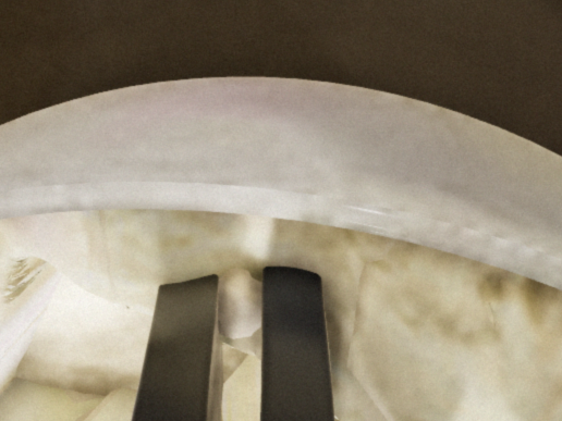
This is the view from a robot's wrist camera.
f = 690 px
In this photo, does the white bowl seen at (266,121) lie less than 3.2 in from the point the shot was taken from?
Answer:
yes
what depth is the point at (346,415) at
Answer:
3.3 in
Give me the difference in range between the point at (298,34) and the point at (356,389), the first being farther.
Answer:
1.4 in
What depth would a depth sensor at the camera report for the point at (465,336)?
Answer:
2.9 in
